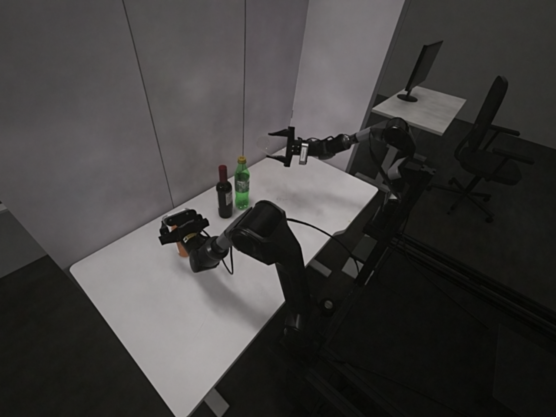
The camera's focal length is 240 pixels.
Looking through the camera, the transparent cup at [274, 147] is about 36.0 inches away.
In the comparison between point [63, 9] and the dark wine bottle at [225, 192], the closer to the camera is point [63, 9].
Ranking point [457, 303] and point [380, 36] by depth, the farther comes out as point [380, 36].
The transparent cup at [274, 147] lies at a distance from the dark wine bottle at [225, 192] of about 9.9 inches.
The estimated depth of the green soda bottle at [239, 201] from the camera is 40.4 inches.
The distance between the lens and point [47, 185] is 25.1 inches.
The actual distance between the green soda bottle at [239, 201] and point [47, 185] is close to 23.3 inches.
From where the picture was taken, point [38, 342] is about 50.0 inches away.
